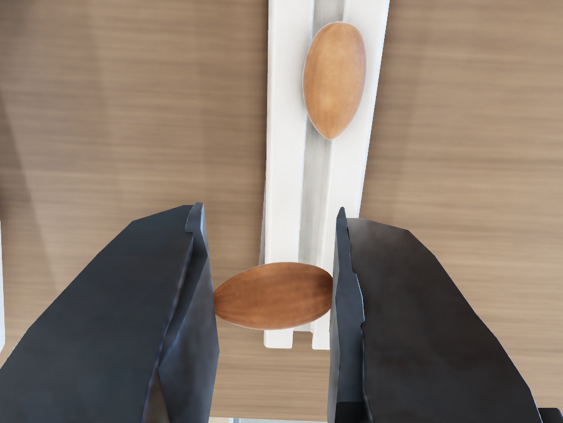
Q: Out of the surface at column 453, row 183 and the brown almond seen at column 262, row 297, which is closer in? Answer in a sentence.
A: Between the surface at column 453, row 183 and the brown almond seen at column 262, row 297, the one closer to the camera is the brown almond seen at column 262, row 297.
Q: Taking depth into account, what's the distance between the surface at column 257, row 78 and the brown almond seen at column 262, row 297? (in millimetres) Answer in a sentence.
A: The estimated distance from the brown almond seen at column 262, row 297 to the surface at column 257, row 78 is 56 millimeters.
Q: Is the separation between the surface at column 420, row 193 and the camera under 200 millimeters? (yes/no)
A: yes
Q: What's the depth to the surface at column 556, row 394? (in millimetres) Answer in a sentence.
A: The surface at column 556, row 394 lies at roughly 181 millimeters from the camera.
